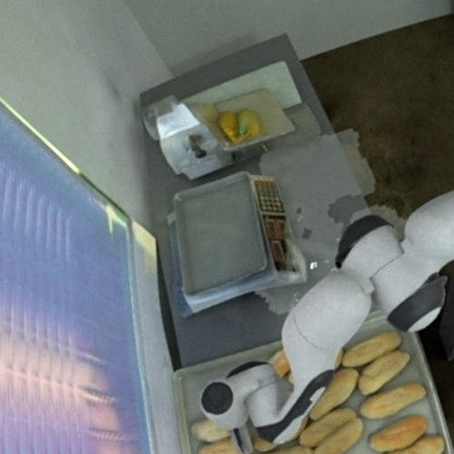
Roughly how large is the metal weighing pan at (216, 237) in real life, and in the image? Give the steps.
Actual size ≈ 24.0 cm
Edges: (177, 241), (259, 225)
Size in the image = √((259 - 177)² + (241 - 225)²) = 84 px
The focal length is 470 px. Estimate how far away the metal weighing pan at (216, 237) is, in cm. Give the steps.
Depth = focal length × actual size / size in the image = 470 × 24.0 / 84 = 134.3 cm
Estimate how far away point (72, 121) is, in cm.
133.2
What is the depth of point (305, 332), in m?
0.764
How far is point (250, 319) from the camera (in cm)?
128.7
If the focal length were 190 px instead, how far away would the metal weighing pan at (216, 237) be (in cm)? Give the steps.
Depth = focal length × actual size / size in the image = 190 × 24.0 / 84 = 54.3 cm
